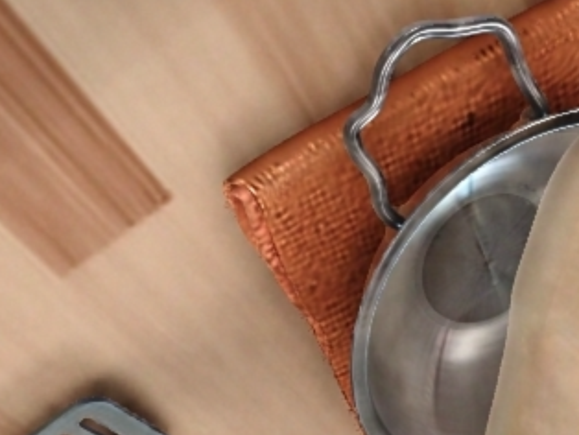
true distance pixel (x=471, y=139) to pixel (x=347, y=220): 3 centimeters
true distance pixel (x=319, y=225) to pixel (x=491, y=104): 5 centimeters
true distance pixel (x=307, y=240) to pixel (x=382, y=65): 5 centimeters
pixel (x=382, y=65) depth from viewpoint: 13 centimeters
